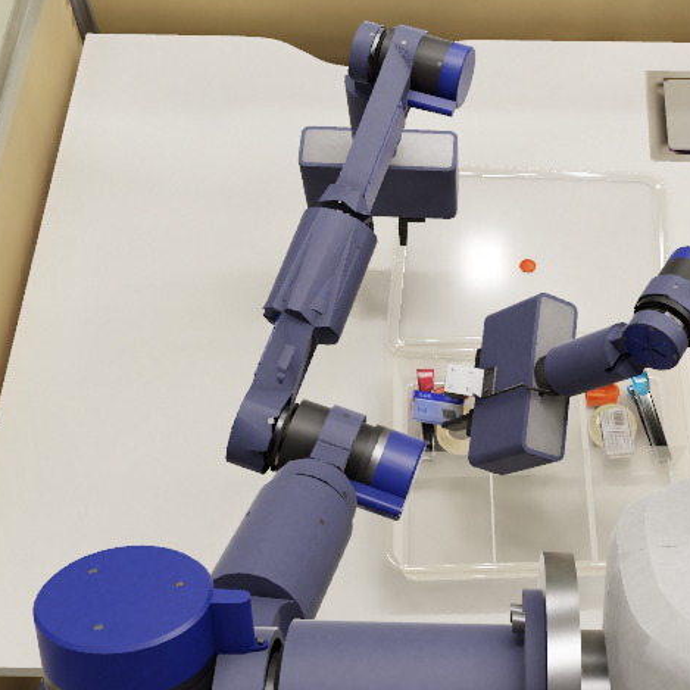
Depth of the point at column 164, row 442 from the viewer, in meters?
From the lens, the point at column 164, row 442 is about 1.36 m away.
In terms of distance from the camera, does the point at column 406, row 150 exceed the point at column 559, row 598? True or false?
true
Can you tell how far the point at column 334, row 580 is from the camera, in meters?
The point at column 334, row 580 appears at a camera distance of 1.26 m.
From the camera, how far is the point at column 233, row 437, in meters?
The point at column 233, row 437 lies at roughly 1.01 m from the camera.
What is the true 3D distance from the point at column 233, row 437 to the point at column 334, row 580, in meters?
The point at column 233, row 437 and the point at column 334, row 580 sit about 0.31 m from each other.
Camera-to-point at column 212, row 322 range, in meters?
In this image, the depth of the point at column 212, row 322 is roughly 1.43 m.
